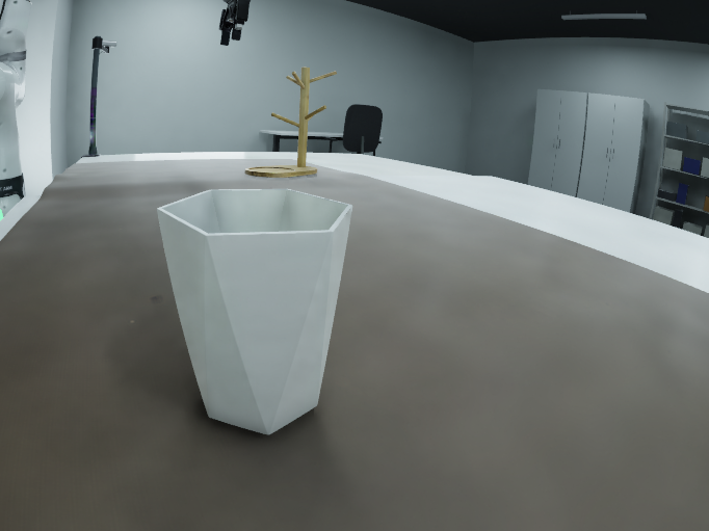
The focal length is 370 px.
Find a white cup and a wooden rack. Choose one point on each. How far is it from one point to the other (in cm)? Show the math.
White cup: pixel (274, 298), depth: about 13.2 cm
Wooden rack: pixel (303, 158), depth: about 101.7 cm
Gap across the image: about 19.1 cm
Depth gap = 101.7 - 13.2 = 88.5 cm
Distance = sqrt(gap across the image^2 + depth gap^2) = sqrt(19.1^2 + 88.5^2) = 90.5 cm
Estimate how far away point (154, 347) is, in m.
0.220
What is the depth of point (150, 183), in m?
0.727
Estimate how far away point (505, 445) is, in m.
0.147
